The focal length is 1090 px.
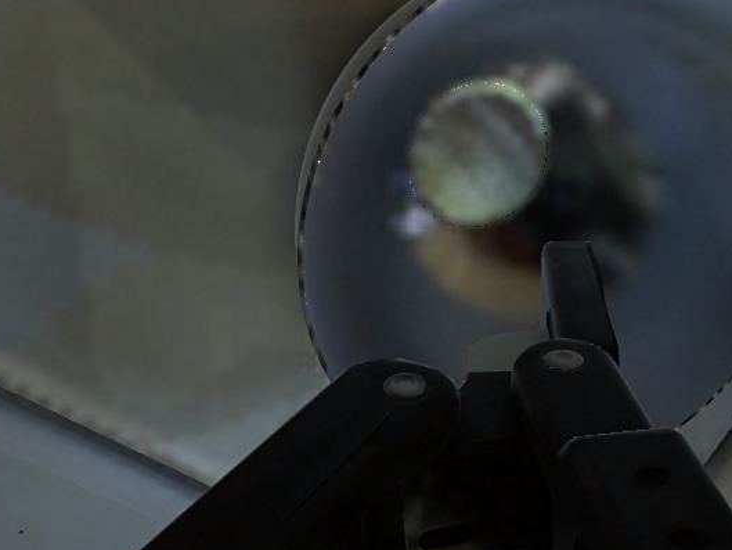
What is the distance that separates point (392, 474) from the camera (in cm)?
11.2

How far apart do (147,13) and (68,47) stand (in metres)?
0.018

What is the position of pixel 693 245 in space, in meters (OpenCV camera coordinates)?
(0.083, -0.007, 0.271)

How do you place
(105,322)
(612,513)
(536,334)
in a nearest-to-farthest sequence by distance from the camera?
1. (612,513)
2. (536,334)
3. (105,322)

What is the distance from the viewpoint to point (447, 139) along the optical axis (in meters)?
0.274

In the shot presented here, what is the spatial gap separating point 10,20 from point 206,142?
49mm

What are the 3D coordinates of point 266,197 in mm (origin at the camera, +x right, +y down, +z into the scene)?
(-24, -19, 269)

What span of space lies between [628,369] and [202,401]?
107 mm

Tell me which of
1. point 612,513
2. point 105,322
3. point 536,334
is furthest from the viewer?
point 105,322

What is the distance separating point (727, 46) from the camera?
0.239m

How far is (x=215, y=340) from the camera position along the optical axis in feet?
0.919

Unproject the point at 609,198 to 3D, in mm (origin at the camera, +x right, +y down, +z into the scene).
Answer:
(64, -20, 283)

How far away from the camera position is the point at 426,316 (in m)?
0.275

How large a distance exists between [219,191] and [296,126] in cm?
2.4

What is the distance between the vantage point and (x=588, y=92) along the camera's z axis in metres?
0.273

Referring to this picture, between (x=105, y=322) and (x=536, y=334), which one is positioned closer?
(x=536, y=334)

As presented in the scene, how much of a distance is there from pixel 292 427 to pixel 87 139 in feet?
0.516

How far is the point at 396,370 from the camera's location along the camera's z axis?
12.3 centimetres

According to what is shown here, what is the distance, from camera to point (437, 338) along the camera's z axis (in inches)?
10.77

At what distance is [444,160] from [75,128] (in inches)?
3.45

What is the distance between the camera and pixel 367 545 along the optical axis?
0.126 metres

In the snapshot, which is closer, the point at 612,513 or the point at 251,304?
the point at 612,513
